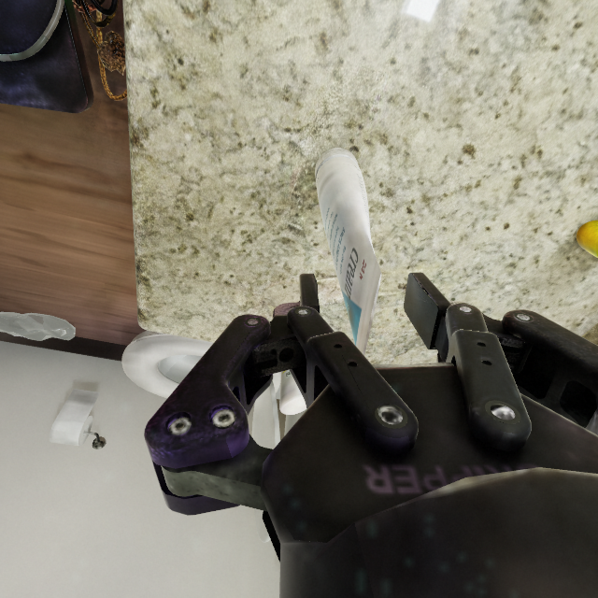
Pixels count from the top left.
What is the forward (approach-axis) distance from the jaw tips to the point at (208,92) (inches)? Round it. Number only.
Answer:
6
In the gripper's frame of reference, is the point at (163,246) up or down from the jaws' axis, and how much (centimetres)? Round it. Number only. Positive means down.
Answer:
4
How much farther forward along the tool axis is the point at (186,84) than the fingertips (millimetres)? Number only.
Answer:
146
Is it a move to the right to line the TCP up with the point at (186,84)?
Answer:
No.
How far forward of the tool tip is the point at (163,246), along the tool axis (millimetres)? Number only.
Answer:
179
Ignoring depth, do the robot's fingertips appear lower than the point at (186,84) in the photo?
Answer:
Yes.
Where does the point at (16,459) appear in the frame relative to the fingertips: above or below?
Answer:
Below.
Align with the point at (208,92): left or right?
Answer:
left
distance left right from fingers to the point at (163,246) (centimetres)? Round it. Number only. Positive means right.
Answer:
-17
